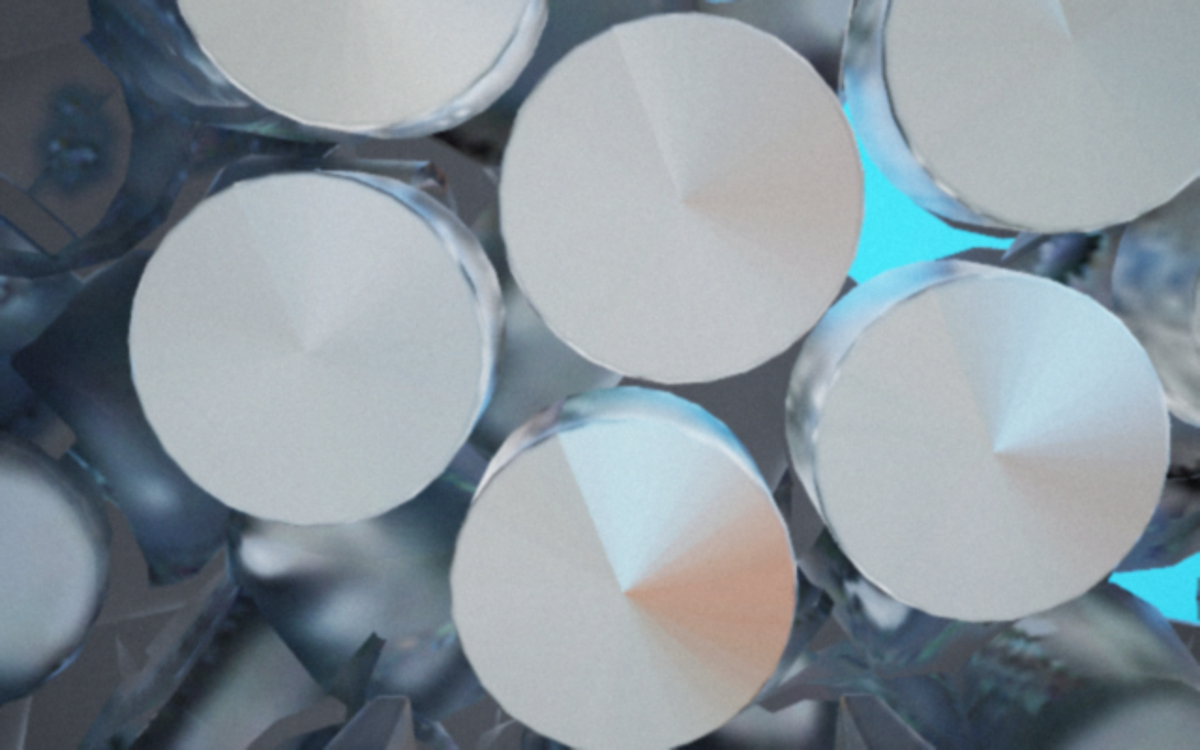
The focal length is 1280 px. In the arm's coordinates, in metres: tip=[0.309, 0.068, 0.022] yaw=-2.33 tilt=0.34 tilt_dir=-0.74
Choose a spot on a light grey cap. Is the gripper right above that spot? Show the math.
Light grey cap: at (689, 263)
Going straight down, the gripper lands at: (624, 686)
Error right in the picture ~ 0.006 m
Error up in the picture ~ 0.042 m
Picture right, in the arm's axes = (cos(yaw), sin(yaw)) = (cos(-2.33), sin(-2.33)) = (-0.688, -0.725)
Picture up, in the arm's axes = (-sin(yaw), cos(yaw)) = (0.725, -0.688)
Move = error right * picture right + error up * picture up = 0.006 * (-0.688, -0.725) + 0.042 * (0.725, -0.688) = (0.026, -0.033) m
New position = tip + move = (0.309, 0.068) + (0.026, -0.033) = (0.335, 0.035) m
Distance to move = sqrt(0.026**2 + (-0.033)**2) = 0.042 m
Lined up (within 0.02 m)? 0.042 >= 0.02, so no
